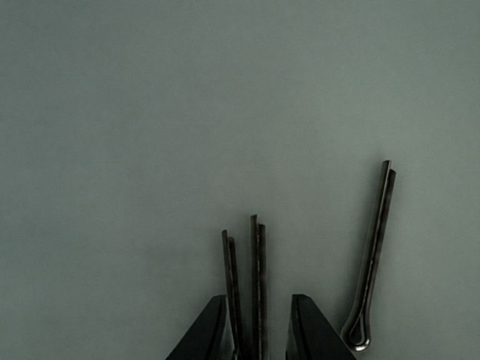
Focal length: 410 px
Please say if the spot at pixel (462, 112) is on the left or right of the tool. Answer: Going by the photo, right.
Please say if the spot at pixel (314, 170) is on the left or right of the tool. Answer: Going by the photo, right.
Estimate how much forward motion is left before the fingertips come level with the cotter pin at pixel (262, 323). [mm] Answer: Roughly 9 mm ahead of the tips.
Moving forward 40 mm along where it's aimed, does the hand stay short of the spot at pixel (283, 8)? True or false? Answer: True
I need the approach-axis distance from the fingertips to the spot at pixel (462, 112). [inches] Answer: 2.1 in ahead.
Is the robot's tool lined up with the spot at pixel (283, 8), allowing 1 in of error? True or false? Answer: False
